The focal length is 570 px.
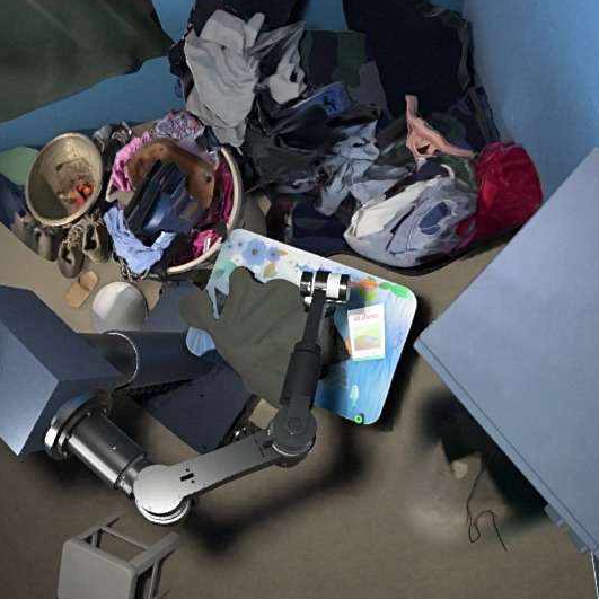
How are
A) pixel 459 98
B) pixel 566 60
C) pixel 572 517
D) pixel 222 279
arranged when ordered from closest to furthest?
pixel 572 517
pixel 566 60
pixel 222 279
pixel 459 98

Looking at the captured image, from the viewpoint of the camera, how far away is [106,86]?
6.513 ft

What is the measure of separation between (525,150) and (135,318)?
1638mm

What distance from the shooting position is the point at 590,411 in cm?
88.4

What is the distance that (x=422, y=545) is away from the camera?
202.9cm

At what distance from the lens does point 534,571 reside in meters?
1.93

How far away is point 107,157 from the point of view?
226.8 centimetres

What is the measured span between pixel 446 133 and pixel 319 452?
1262 mm

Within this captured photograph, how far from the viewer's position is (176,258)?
1.70 meters

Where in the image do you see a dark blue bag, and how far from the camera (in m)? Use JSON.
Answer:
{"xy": [153, 214], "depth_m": 1.476}

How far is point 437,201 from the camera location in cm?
168.2

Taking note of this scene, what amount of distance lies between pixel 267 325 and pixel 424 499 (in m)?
1.00

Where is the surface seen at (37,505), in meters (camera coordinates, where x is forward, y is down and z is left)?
(2.392, 1.011, 1.237)

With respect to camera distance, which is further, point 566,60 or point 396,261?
point 396,261

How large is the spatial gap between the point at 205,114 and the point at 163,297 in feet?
2.53

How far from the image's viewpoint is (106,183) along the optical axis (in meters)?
2.30

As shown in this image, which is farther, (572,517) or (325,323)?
(325,323)

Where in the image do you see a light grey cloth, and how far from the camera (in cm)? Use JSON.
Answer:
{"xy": [221, 79], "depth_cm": 139.4}

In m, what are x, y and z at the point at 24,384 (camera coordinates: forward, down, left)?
(0.928, 0.164, 0.490)
